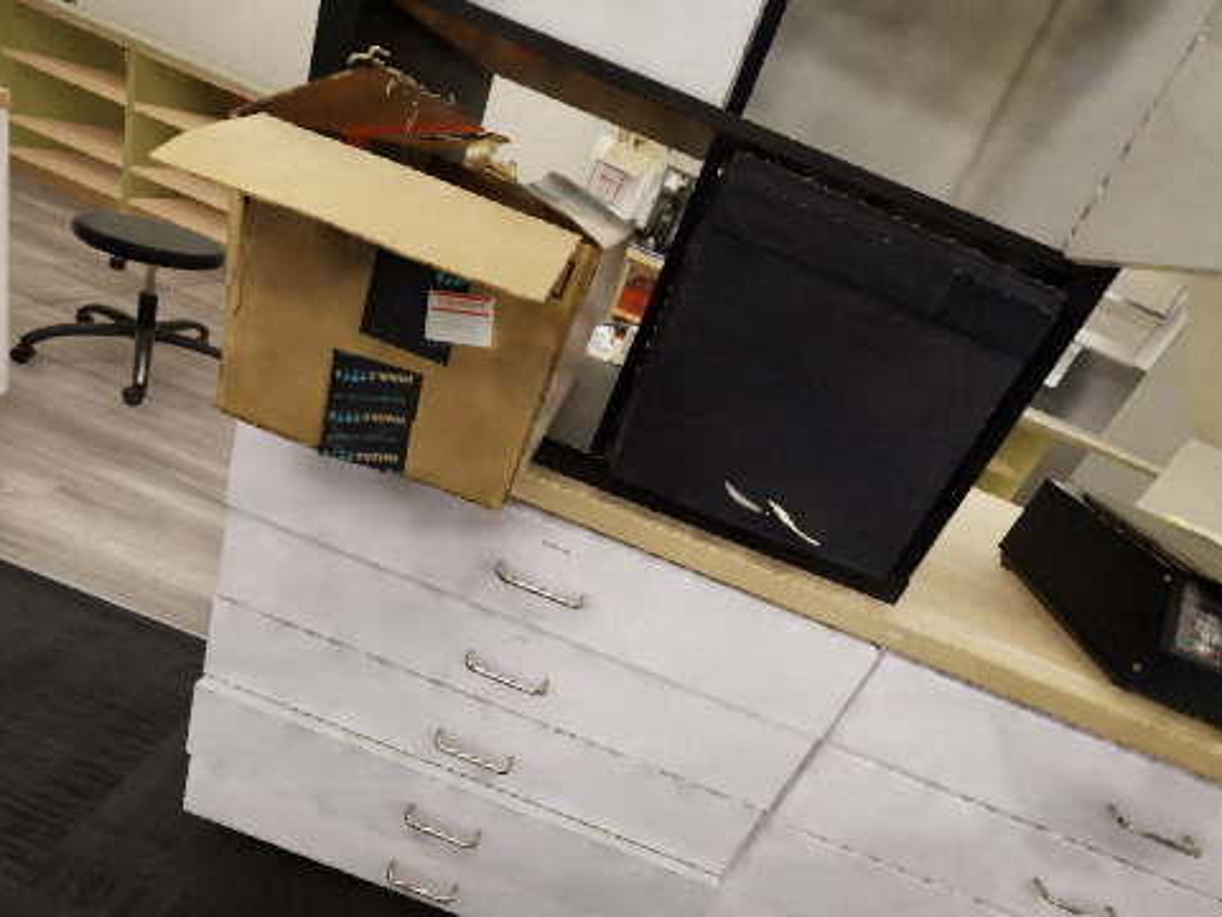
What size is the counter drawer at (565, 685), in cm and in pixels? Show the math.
Physical size ≈ 76.0 cm
Edge pixels: (221, 548), (791, 776)
Size in pixels = sqrt((791 - 221)^2 + (776 - 548)^2) = 614 px
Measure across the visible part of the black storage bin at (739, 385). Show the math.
Physical size ≈ 32.7 cm
Edge pixels: (762, 537), (899, 219)
Size in pixels = sqrt((899 - 762)^2 + (537 - 219)^2) = 346 px
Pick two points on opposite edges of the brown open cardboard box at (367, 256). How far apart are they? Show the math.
Physical size ≈ 32.5 cm
Edge pixels: (272, 432), (451, 102)
Size in pixels = sqrt((451 - 272)^2 + (432 - 102)^2) = 375 px
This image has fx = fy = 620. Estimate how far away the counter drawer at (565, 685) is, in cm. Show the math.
Depth = focal length * physical size / size in pixels = 620 * 76.0 / 614 = 76.7 cm
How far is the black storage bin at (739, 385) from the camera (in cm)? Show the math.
Depth = focal length * physical size / size in pixels = 620 * 32.7 / 346 = 58.6 cm
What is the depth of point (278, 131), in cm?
39.4
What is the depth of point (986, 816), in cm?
76.4
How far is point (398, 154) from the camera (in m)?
0.681
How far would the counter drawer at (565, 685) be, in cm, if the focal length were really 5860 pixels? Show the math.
Depth = focal length * physical size / size in pixels = 5860 * 76.0 / 614 = 725.3 cm
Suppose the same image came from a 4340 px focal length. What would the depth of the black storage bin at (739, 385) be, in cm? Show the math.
Depth = focal length * physical size / size in pixels = 4340 * 32.7 / 346 = 410.2 cm
